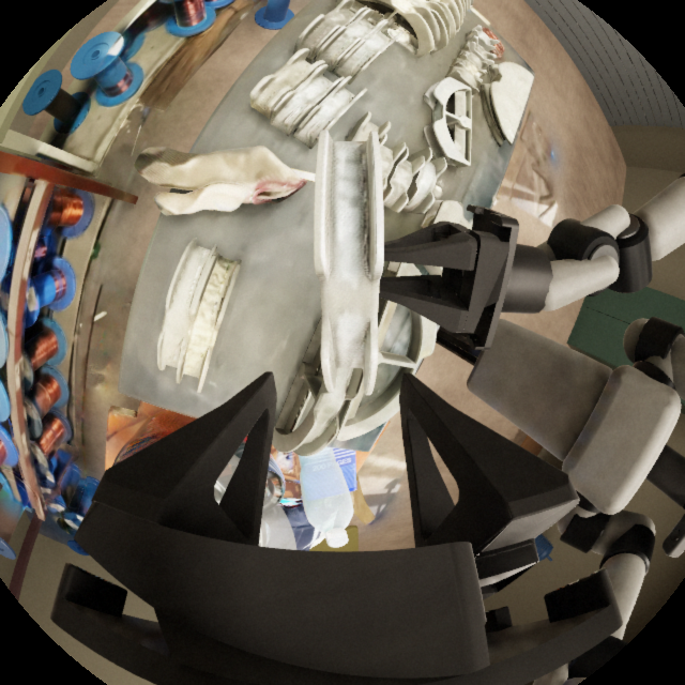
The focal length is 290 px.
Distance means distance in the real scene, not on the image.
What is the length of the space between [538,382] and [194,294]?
526 millimetres

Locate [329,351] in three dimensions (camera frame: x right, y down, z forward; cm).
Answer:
(-0.8, 0.5, 16.5)

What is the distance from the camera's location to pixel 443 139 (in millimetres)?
325

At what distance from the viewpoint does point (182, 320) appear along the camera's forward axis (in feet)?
0.916

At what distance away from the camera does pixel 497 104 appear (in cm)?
32.3

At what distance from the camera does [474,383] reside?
53.8 centimetres

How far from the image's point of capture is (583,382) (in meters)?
0.332

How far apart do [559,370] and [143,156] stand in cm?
66.1

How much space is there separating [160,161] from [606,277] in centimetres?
44.0

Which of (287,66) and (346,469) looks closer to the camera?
(287,66)

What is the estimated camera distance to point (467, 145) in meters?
0.346

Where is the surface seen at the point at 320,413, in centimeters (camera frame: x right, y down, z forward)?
(-2.6, 8.5, 33.4)

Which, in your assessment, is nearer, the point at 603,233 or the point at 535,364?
the point at 603,233

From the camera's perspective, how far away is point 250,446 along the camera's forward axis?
0.311 ft

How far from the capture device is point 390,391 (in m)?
0.467

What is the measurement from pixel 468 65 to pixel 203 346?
23.76 inches

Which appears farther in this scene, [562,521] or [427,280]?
[562,521]
